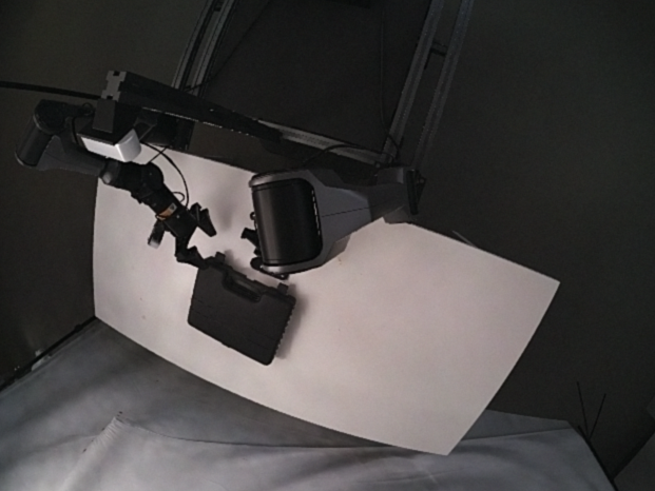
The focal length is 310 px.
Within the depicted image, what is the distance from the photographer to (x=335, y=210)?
0.935 ft

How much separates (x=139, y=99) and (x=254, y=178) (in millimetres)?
150

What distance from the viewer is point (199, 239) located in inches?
30.91

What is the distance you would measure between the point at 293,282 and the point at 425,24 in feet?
2.39

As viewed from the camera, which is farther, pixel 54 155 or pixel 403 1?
pixel 403 1

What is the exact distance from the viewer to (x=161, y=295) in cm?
85.3

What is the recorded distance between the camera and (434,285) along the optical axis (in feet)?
2.32

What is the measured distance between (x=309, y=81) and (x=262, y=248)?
556 millimetres

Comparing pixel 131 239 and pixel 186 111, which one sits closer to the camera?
pixel 186 111

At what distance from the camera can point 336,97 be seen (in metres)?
0.68

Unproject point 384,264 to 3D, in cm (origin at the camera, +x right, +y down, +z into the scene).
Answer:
(13.5, 4.6, 71.7)

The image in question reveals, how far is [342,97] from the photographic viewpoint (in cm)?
67.4

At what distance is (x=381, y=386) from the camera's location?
0.80 m

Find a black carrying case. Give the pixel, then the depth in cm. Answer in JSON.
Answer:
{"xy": [214, 291], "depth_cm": 74.6}

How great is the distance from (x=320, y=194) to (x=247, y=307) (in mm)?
541

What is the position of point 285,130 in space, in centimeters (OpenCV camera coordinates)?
(-10.6, -28.5, 71.6)

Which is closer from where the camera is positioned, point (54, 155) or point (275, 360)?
point (54, 155)

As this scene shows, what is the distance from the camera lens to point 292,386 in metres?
0.84
